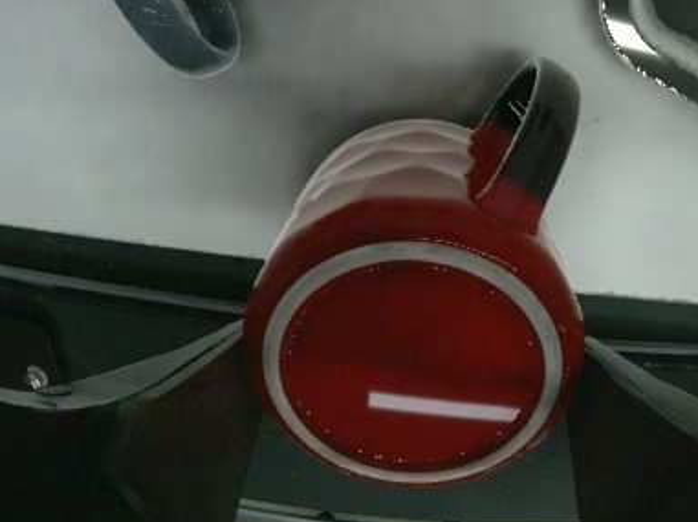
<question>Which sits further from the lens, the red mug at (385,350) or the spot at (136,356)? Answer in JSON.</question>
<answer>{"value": "spot at (136,356)"}</answer>
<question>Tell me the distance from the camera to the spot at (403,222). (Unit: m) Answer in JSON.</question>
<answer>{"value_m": 0.104}</answer>
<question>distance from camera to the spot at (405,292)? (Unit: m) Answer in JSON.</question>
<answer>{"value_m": 0.111}</answer>
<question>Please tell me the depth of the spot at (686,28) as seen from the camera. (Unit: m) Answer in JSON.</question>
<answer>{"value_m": 0.149}</answer>
